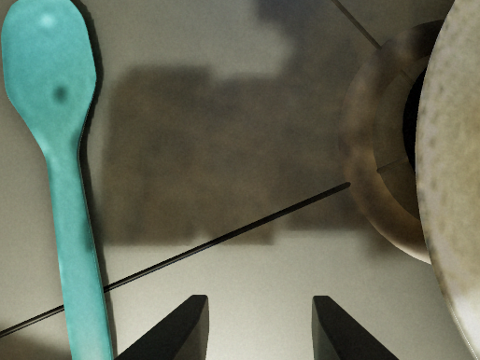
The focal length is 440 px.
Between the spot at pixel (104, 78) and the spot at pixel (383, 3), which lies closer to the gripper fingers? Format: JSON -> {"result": "spot at pixel (104, 78)"}
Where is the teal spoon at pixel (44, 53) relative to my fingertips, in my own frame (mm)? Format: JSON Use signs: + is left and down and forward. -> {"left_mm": 96, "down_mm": -62, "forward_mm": 100}
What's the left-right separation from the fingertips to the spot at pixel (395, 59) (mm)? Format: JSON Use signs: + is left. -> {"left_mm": -59}
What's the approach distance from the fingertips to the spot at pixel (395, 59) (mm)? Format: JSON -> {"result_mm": 105}
